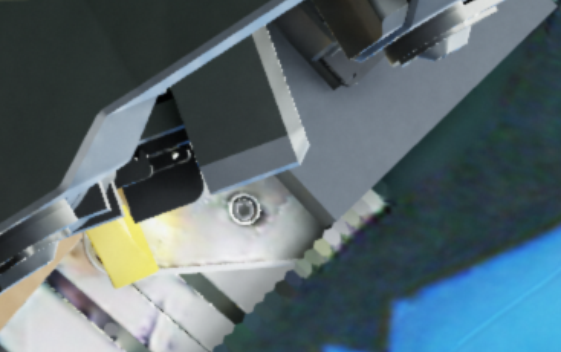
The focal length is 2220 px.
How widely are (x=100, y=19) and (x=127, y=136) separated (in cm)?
4.5

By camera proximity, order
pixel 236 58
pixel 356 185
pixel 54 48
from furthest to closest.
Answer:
1. pixel 356 185
2. pixel 236 58
3. pixel 54 48

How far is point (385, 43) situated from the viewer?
80.9cm

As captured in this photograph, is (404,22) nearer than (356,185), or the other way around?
(404,22)

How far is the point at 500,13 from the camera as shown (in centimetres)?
96.6

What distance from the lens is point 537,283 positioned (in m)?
0.98

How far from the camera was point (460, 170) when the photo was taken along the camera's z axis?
969 millimetres

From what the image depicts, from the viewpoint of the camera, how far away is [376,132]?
3.102 feet

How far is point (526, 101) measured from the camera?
0.98 meters

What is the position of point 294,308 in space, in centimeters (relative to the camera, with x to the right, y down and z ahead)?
(0.6, 5.6, 94.8)

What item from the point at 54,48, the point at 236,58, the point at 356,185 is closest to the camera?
the point at 54,48

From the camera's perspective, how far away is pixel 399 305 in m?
0.97

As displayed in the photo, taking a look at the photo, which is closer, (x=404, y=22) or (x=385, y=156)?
(x=404, y=22)

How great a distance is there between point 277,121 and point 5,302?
942mm

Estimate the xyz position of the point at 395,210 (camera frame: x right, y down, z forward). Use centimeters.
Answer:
(4.9, 1.5, 95.9)

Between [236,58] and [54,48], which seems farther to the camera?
[236,58]

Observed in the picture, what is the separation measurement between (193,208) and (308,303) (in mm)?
63

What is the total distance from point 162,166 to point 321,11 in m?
0.08

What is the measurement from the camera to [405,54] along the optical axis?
81.9 cm

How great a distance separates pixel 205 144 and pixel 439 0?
0.324 feet

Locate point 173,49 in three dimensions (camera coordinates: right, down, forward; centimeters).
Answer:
(-2.8, -3.3, 58.3)

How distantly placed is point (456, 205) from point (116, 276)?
0.499ft

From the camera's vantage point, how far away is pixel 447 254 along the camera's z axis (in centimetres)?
96.6
